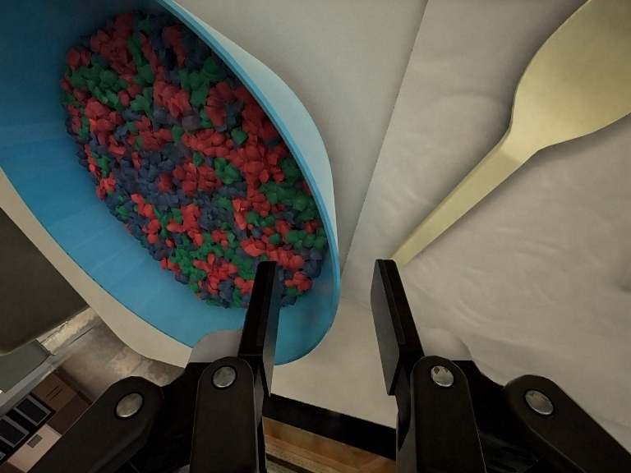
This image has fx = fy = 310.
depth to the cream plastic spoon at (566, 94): 98 millimetres
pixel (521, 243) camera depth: 134 millimetres
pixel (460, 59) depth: 106 millimetres
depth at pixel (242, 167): 126 millimetres
